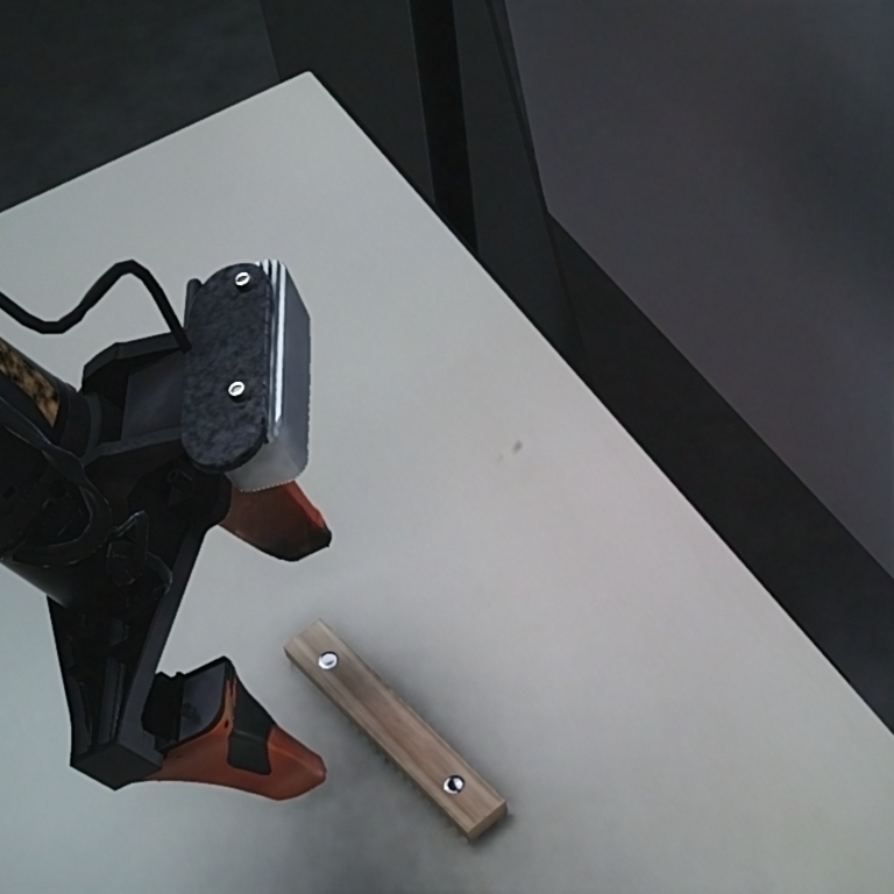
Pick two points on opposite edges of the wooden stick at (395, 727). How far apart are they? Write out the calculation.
True size: about 1.9 cm
Endpoints: (376, 747), (413, 710)
Size in pixels = sqrt((413 - 376)^2 + (747 - 710)^2) = 52 px
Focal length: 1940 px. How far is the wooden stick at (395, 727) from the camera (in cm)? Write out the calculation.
Depth = focal length * true size / size in pixels = 1940 * 1.9 / 52 = 70.9 cm
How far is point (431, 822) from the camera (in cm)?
69.2
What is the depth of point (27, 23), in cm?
223.9
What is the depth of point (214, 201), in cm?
90.9
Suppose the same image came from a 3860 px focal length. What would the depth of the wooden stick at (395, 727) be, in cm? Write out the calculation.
Depth = focal length * true size / size in pixels = 3860 * 1.9 / 52 = 141.0 cm
